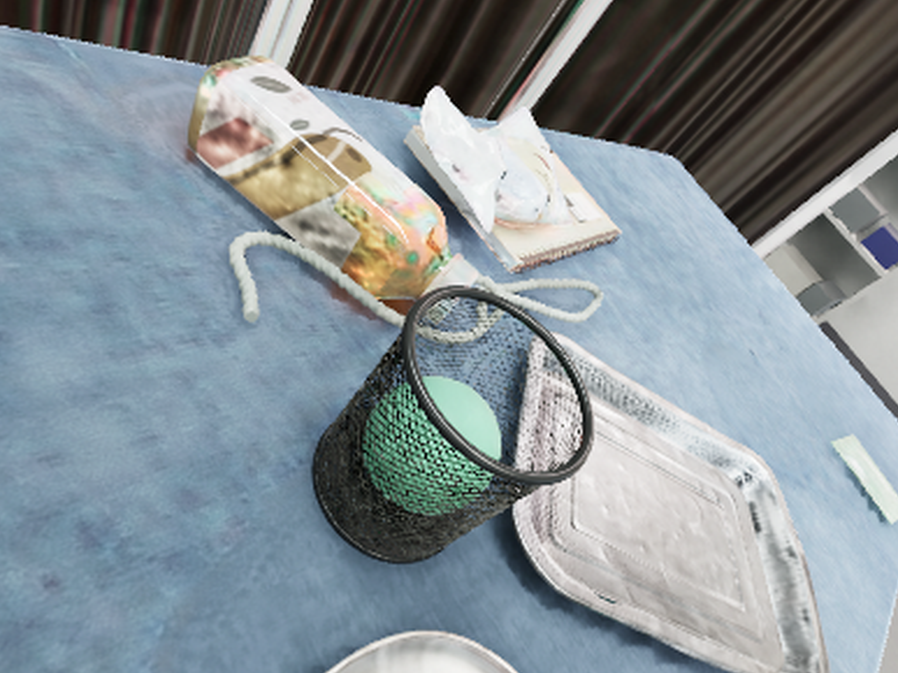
(1) Checking: how far is the rectangular metal tray @ (701,574) from my camera right now? Reply in plain English.
Solution: 37.9 centimeters, roughly.
(2) From where the camera stands, is the drink bottle @ (274,165) or the black mesh pen cup @ (430,541) closer? Reply in plain English.
Solution: The black mesh pen cup is nearer.
(3) How far does the drink bottle @ (274,165) extend at its longest? Reply in plain English.
Solution: Estimated 15.6 centimeters.
(4) How far into the scene is the braided cord @ (305,256), counting from the camera? Reply in plain English.
Solution: The camera is 32.3 centimeters from the braided cord @ (305,256).
(5) Tell me if the drink bottle @ (274,165) is wider than 2.9 centimeters. Yes or no?
Solution: yes
